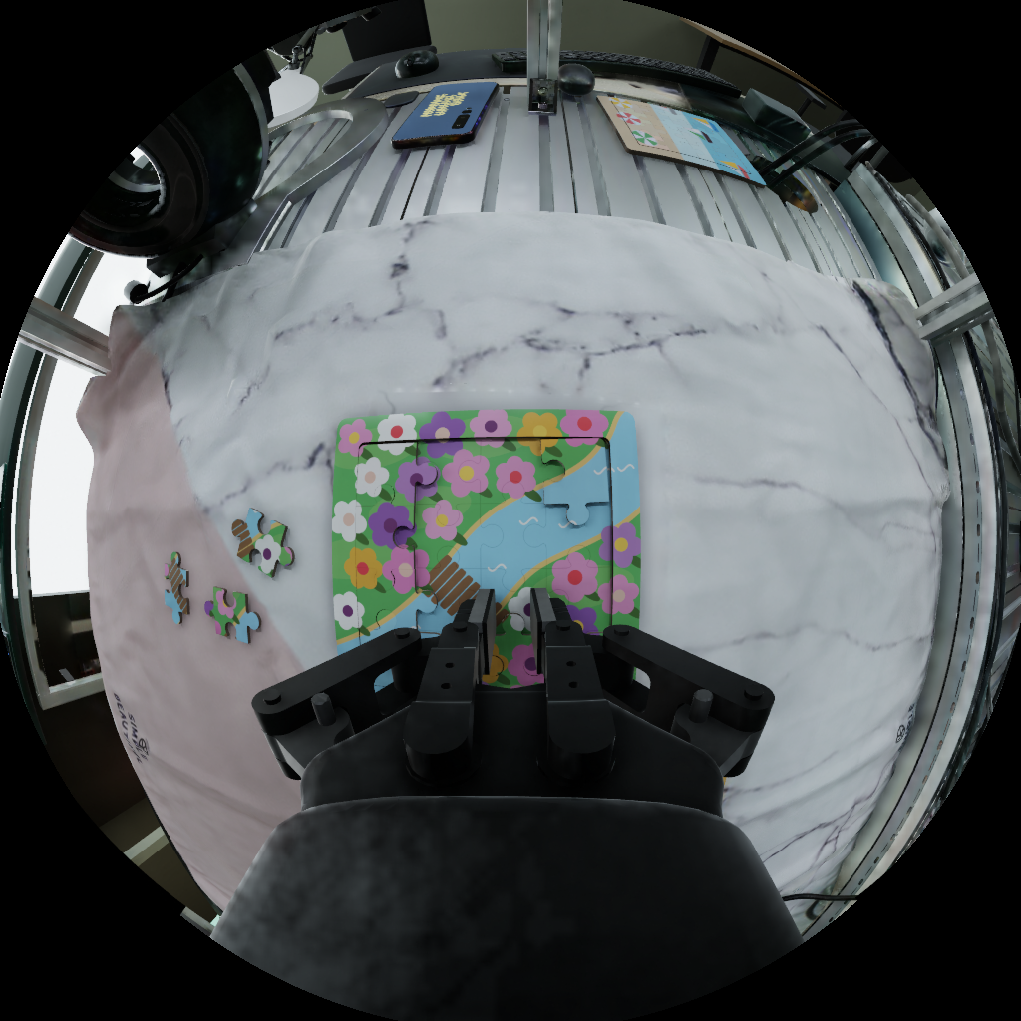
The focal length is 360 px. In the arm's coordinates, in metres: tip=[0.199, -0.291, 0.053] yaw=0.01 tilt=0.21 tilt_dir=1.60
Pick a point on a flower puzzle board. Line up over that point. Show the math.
Flower puzzle board: pixel (510, 526)
Spot straight below the gripper: (513, 610)
Offset right in the picture ≈ -0.001 m
Offset up in the picture ≈ 0.039 m
Picture right, in the arm's axes = (cos(yaw), sin(yaw)) = (cos(0.01), sin(0.01)) = (1.000, 0.010)
Picture up, in the arm's axes = (-sin(yaw), cos(yaw)) = (-0.010, 1.000)
Move = offset right * picture right + offset up * picture up = -0.001 * (1.000, 0.010) + 0.039 * (-0.010, 1.000) = (-0.001, 0.039) m
Target = tip + move = (0.199, -0.291) + (-0.001, 0.039) = (0.198, -0.252) m
Distance to move = sqrt((-0.001)^2 + 0.039^2) = 0.039 m
Lined up to begin with (within 0.02 m)? 0.039 >= 0.02, so no
